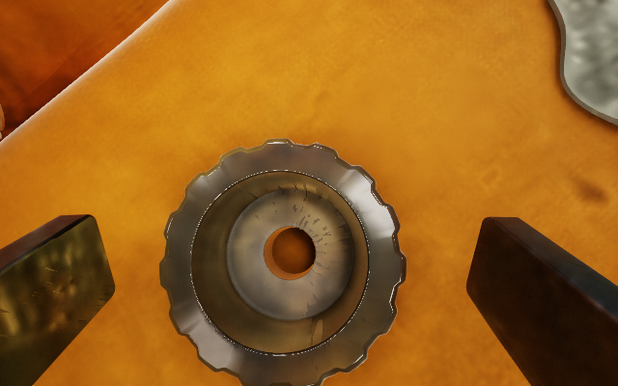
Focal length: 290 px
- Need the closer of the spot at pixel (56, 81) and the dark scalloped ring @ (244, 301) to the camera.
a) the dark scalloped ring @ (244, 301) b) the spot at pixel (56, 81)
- a
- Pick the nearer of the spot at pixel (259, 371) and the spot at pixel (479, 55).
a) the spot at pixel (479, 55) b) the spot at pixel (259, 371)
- b
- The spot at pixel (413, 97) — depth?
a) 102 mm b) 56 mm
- a
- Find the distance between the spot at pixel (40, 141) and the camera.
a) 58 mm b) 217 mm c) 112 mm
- c
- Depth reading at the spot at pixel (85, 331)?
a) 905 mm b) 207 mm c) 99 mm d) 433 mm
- c
